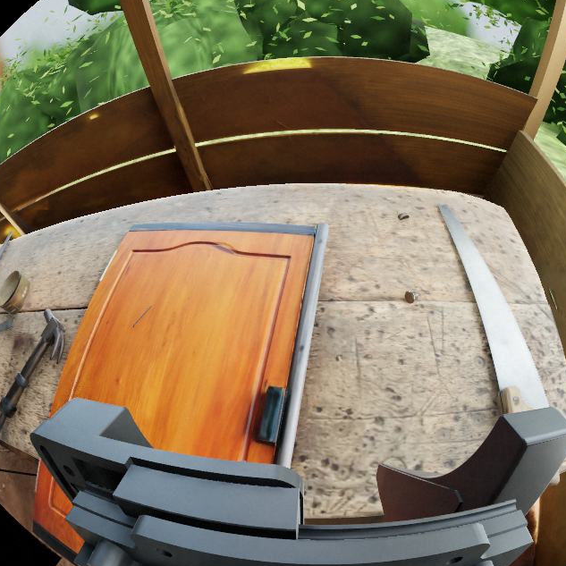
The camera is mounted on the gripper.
How deep is the hand saw at [517, 365] relative to the fingertips, in the gripper's pointing direction in meters? Just the number. 0.232
What is the Euclidean distance from the gripper fingertips to pixel [349, 466] in meters? Just the number. 0.227
Say how far the tool tip is from pixel [187, 355]. Use meters. Just the number. 0.313
Check the distance from my fingertips to pixel [223, 358]. Use meters. Just the number. 0.280
Which way, and how far, should the hand shift sideways to be centered on the hand saw at [517, 365] in meters? Just the number. Use signs: + is right. 0.326
